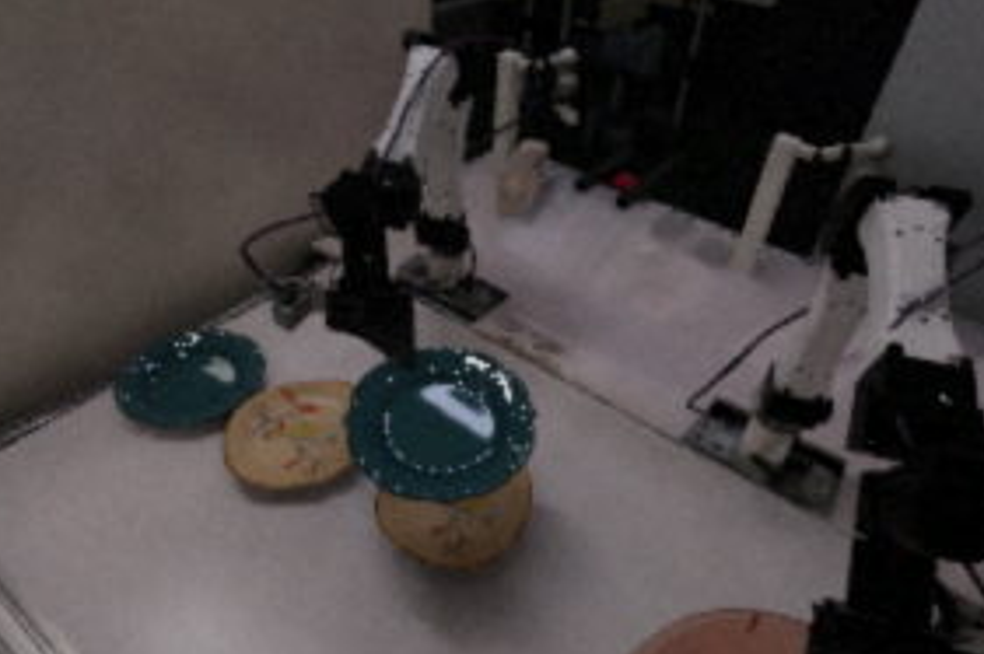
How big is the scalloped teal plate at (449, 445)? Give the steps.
Real size: about 21.1 cm
Edges: (343, 413), (535, 437)
Size in the image = sqrt((535 - 343)^2 + (437 - 413)^2) = 193 px
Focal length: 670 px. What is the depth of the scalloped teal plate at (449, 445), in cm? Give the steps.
Distance from the camera = focal length * real size / size in the image = 670 * 21.1 / 193 = 73.2 cm
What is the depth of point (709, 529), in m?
0.892
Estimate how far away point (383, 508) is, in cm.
85.6
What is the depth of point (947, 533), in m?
0.427
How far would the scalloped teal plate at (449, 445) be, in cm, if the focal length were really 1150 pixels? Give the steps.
Distance from the camera = focal length * real size / size in the image = 1150 * 21.1 / 193 = 125.7 cm
